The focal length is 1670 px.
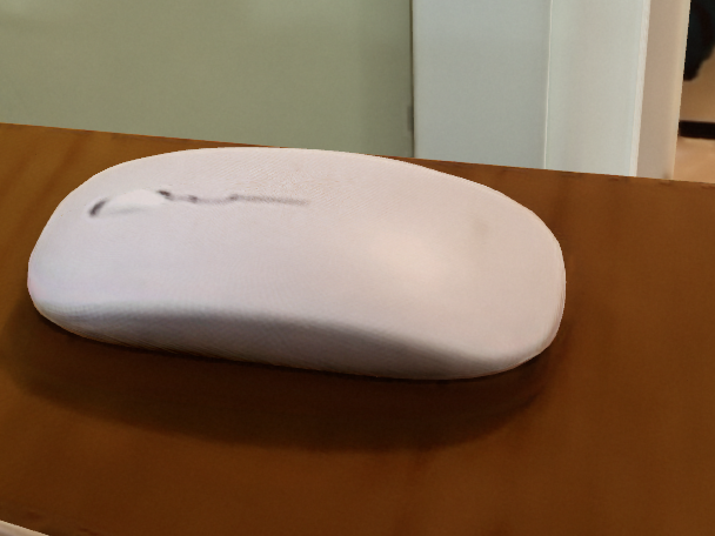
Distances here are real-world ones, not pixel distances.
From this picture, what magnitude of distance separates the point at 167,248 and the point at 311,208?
0.099 feet

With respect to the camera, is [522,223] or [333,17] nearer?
[522,223]

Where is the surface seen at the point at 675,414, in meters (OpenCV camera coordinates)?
(0.063, 0.029, 0.333)

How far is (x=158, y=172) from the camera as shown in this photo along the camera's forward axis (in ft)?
1.18

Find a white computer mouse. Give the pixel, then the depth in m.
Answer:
(465, 279), 0.333 m

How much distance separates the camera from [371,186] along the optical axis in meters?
0.35

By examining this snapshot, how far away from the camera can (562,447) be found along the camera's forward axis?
0.33 m

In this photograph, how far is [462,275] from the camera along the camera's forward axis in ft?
1.09

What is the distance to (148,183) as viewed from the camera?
355mm

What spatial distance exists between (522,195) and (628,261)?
0.114 ft

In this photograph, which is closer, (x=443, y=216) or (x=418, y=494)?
(x=418, y=494)

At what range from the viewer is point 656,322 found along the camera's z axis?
357mm

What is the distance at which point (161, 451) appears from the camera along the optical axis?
0.33 meters

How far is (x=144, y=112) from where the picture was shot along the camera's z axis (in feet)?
2.71

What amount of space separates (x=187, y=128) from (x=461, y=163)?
0.43 meters

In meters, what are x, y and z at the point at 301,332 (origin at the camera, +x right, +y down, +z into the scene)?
(-0.011, 0.013, 0.336)

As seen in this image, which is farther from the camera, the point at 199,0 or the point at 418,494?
the point at 199,0

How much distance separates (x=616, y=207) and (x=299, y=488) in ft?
0.38
